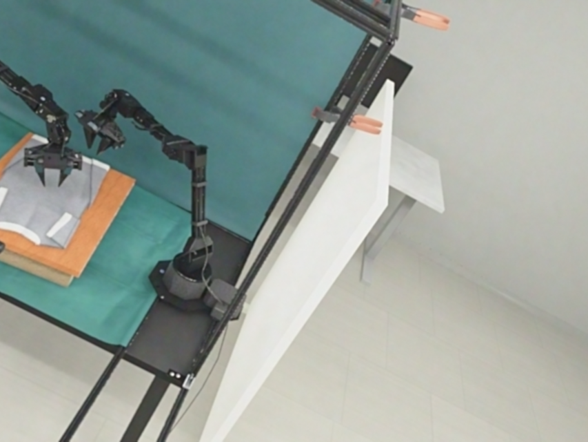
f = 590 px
how far apart the wooden platform at 78,255 and point 155,406
Give it in metres. A rough figure will do.
approximately 0.5 m
Looking at this photo, is point 354,19 or point 41,109 farther from where the picture was taken?
point 41,109
Report the depth value at the wooden platform at 78,255. Give it in metres. A rough figure will do.
approximately 1.6 m
Point 132,358 and point 104,40: distance? Give it in metres. A rough figure will do.
approximately 1.0 m
Checking: how far is point 156,128 from my camera right now? Give it in metres. A rough figure will do.
approximately 1.7 m
